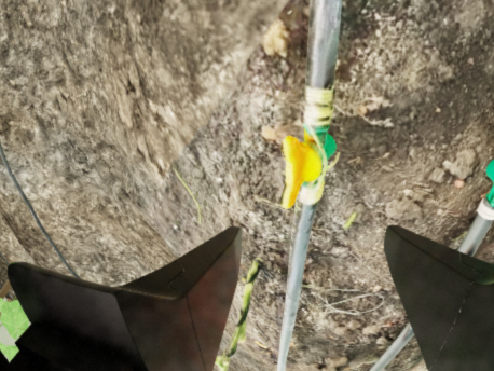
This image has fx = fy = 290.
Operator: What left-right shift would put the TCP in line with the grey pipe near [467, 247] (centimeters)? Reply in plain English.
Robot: Around 16.6 cm to the right.
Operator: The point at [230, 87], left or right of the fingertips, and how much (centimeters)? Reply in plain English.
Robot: Roughly 6.2 cm to the left.
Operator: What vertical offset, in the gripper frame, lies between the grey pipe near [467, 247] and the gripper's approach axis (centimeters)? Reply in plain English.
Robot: Shift 8.6 cm down to line up.
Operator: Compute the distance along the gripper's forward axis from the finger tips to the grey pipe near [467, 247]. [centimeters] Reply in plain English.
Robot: 10.6 cm.
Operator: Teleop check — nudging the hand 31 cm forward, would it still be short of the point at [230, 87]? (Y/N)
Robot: N
